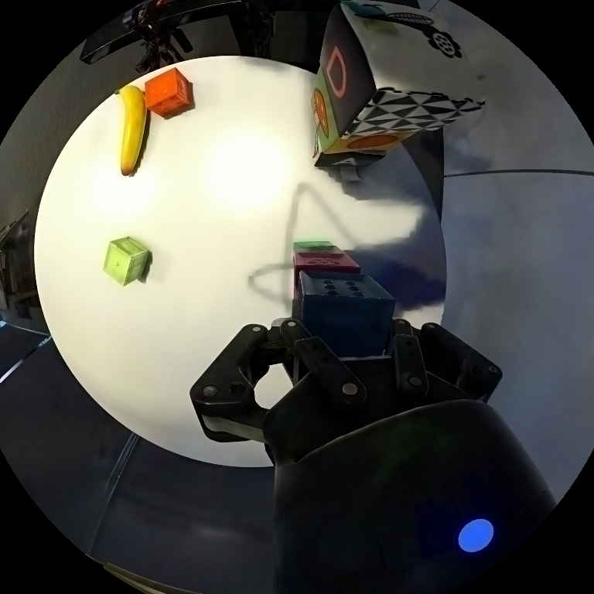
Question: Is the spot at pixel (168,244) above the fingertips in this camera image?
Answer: yes

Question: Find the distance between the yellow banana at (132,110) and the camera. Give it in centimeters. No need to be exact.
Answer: ~20 centimetres

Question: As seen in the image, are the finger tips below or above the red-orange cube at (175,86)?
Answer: below

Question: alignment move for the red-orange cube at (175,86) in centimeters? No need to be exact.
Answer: 19 centimetres left, 27 centimetres up

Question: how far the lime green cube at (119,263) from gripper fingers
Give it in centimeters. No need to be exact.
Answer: ~32 centimetres

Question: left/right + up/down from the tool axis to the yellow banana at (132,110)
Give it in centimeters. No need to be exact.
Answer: 28 centimetres left, 26 centimetres up

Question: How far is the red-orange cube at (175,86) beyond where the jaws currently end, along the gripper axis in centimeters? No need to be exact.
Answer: ~13 centimetres

